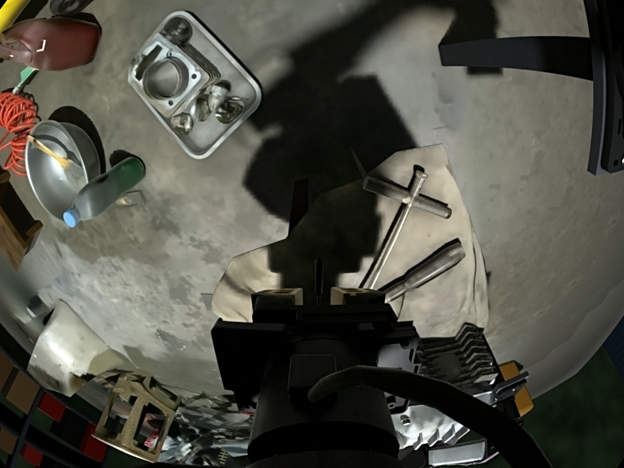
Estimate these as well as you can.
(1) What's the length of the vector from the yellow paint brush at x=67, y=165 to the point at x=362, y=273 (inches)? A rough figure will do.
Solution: I'd say 28 inches.
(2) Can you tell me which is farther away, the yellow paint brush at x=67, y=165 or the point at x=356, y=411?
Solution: That's the yellow paint brush at x=67, y=165.
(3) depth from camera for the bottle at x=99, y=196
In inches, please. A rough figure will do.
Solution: 14 inches or so.
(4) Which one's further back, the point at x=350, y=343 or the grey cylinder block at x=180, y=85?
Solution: Farther: the grey cylinder block at x=180, y=85
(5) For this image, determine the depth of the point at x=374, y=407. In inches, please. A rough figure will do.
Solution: The depth is 3 inches.
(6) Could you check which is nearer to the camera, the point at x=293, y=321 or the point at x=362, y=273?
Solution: Looks like the point at x=293, y=321.
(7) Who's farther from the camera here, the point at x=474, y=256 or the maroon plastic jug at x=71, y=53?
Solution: Probably the maroon plastic jug at x=71, y=53.
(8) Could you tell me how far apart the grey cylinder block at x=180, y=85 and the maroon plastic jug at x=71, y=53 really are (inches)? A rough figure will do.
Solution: That's roughly 11 inches.
